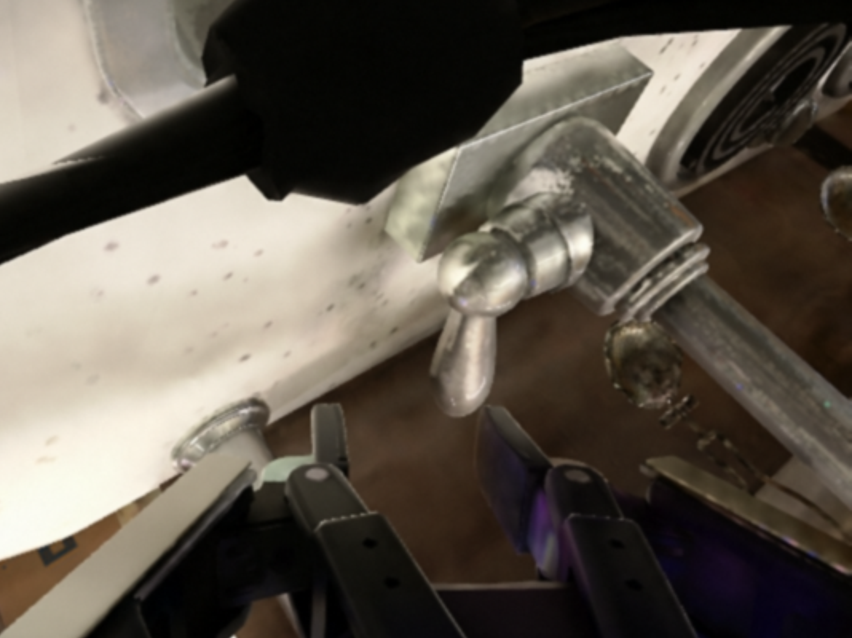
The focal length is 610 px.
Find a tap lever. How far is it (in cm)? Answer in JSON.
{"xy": [463, 353], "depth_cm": 18.8}
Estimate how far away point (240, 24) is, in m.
0.038
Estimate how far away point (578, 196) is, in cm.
17.3
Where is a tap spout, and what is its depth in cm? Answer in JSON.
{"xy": [817, 431], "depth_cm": 15.1}
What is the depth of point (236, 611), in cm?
11.3
